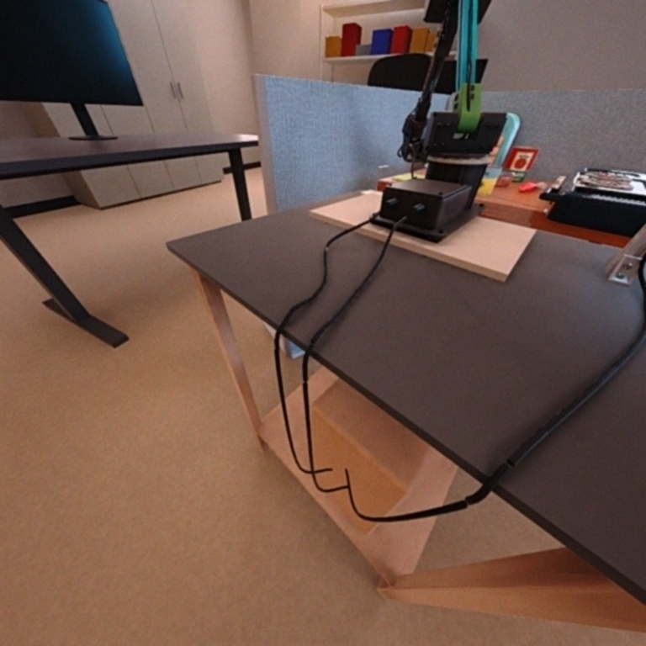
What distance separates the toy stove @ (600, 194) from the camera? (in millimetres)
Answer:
Approx. 437 millimeters.
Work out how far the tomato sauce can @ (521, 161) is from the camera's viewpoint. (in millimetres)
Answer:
Approx. 661 millimeters.
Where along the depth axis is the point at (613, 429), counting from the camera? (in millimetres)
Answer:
Approx. 146 millimeters.
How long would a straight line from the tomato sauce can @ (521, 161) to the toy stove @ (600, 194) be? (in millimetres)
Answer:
Approx. 313 millimeters.
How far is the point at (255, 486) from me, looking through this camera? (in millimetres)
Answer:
Approx. 717 millimeters.
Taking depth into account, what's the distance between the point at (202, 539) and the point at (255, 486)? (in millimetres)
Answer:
Approx. 165 millimeters.
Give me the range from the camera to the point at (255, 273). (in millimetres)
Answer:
Approx. 274 millimeters.
